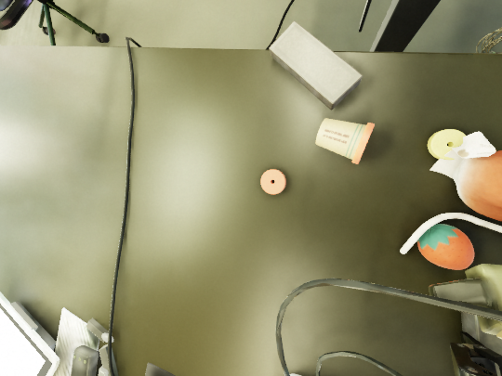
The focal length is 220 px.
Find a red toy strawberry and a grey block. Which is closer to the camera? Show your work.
Red toy strawberry: pixel (436, 239), depth ≈ 23.8 cm
Grey block: pixel (303, 46), depth ≈ 30.2 cm
Compare the depths: 23.8 < 30.2
Closer: red toy strawberry
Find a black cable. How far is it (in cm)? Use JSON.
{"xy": [123, 226], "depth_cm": 41.1}
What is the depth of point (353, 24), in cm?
98.8
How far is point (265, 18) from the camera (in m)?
1.12
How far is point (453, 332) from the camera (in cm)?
25.9
